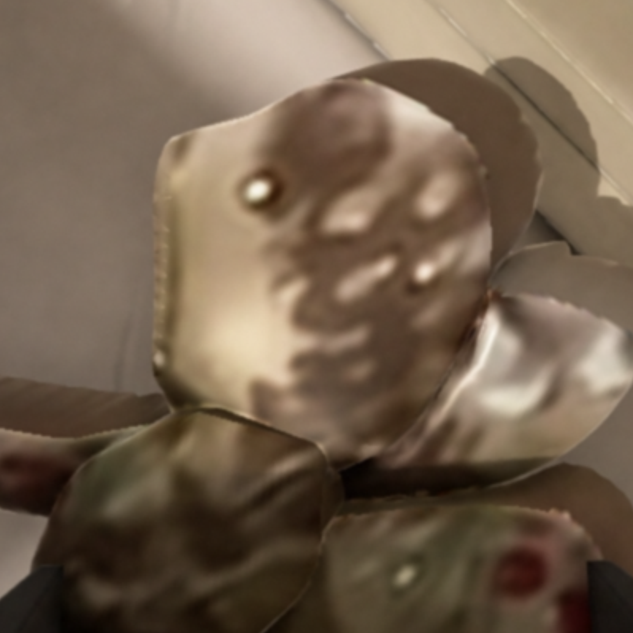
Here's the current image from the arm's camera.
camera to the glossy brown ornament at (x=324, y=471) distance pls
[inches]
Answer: 4.2 in
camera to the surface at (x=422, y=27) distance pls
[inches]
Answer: 7.0 in
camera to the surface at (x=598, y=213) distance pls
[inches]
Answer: 6.8 in
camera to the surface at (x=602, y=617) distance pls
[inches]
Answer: 4.0 in
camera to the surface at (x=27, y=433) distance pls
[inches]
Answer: 4.3 in
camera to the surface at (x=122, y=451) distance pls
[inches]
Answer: 4.3 in
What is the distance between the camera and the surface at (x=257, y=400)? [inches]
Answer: 4.3 in
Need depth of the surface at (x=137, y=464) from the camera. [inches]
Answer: 4.2 in
